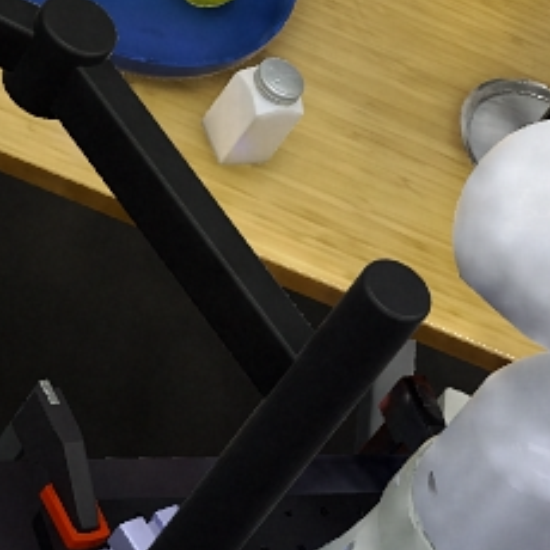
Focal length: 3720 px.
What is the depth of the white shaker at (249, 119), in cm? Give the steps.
Actual span ≈ 7.6 cm
Opposite edges: (217, 161), (291, 65)
Span in the image = √((291 − 217)² + (161 − 65)²) = 121 px
Depth = focal length × actual span / span in the image = 3720 × 7.6 / 121 = 233.7 cm
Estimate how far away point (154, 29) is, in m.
2.283
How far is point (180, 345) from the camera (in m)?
3.311
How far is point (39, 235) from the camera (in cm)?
332.0
